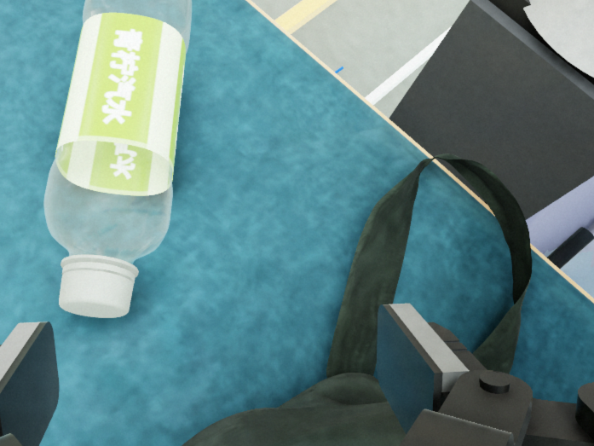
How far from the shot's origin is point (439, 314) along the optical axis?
31.5cm

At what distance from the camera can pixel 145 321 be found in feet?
0.919

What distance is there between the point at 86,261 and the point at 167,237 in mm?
60

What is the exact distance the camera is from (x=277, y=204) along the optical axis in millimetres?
317

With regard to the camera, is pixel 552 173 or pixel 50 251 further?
pixel 552 173

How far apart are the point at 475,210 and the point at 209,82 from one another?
16.5 cm

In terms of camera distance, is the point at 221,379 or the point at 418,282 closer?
the point at 221,379

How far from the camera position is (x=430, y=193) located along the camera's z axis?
34.0 centimetres

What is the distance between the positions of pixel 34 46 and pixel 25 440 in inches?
10.39

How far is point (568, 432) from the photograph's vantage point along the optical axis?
0.103m

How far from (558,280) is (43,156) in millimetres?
280

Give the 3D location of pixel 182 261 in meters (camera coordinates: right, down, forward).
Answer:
(-0.057, 0.019, 0.295)

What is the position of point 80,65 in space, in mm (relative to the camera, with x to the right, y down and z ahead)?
(-100, -73, 268)

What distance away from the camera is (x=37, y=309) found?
0.271m

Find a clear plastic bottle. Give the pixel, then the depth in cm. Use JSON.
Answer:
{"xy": [136, 147], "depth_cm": 25.3}

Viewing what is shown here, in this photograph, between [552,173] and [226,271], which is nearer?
[226,271]

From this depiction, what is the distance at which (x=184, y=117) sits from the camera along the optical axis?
32.4 centimetres

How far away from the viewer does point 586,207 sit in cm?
58.2
